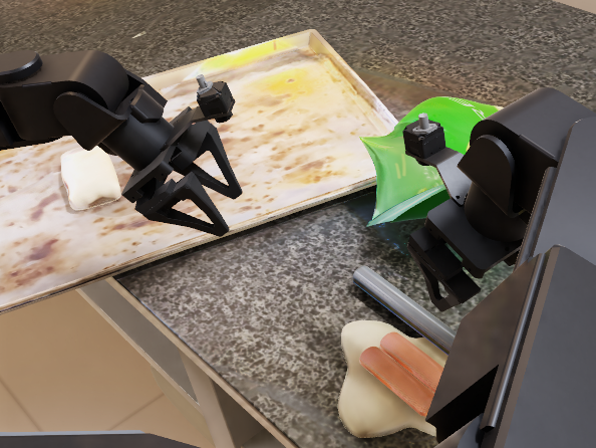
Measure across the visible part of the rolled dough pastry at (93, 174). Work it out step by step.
Physical size ≈ 6.6 cm
Edges: (64, 184), (114, 168)
Apparent size = √((114 − 64)² + (184 − 168)²) = 52 px
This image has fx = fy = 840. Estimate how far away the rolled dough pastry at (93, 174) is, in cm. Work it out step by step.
Distance = focal length × physical size / apparent size = 840 × 6.6 / 52 = 106.6 cm
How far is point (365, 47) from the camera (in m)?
1.36
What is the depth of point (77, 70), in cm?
76.6
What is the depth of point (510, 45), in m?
1.31
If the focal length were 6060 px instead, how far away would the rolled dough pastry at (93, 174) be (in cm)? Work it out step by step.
Distance = focal length × physical size / apparent size = 6060 × 6.6 / 52 = 769.2 cm
